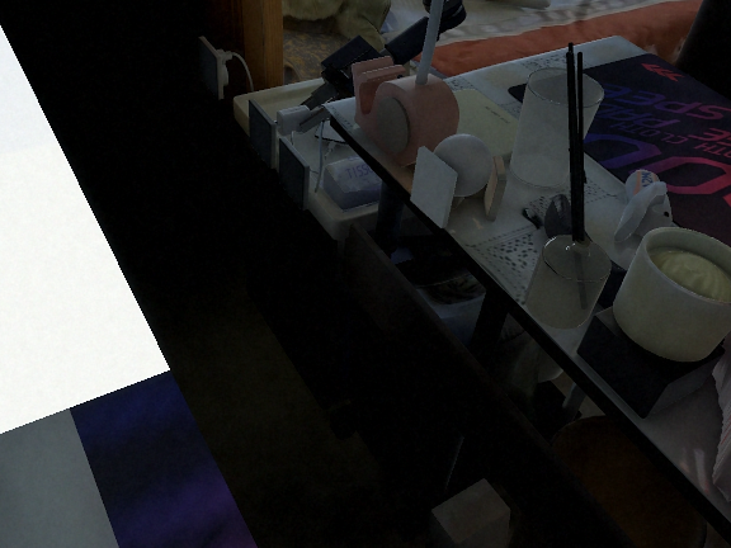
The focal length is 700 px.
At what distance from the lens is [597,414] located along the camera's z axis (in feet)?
5.01

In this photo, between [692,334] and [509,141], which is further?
[509,141]

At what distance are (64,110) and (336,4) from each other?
1.12m

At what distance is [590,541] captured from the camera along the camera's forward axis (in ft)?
2.58

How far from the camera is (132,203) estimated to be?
73.99 inches

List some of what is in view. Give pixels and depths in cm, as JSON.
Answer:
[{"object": "white candle jar", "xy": [691, 301], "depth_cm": 54.2}, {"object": "flat dark box", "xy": [644, 374], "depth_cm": 58.9}, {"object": "white charger plug", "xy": [291, 118], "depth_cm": 115.8}]

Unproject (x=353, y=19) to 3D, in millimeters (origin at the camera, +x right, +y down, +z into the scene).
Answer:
(-26, -543, 1490)

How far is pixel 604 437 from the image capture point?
1.15 metres

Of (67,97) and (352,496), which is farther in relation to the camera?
(67,97)

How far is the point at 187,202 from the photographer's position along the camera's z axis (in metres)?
1.90

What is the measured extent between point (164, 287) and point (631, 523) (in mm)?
1120

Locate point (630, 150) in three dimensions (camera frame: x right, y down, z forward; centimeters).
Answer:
(34.2, -16.0, 91.2)

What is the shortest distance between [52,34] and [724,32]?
2.20 metres

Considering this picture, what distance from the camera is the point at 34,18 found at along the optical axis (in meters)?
2.57

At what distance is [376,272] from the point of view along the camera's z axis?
1041 millimetres

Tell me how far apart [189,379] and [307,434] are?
285mm

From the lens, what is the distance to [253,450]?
1.38 meters

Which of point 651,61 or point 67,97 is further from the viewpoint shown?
point 67,97
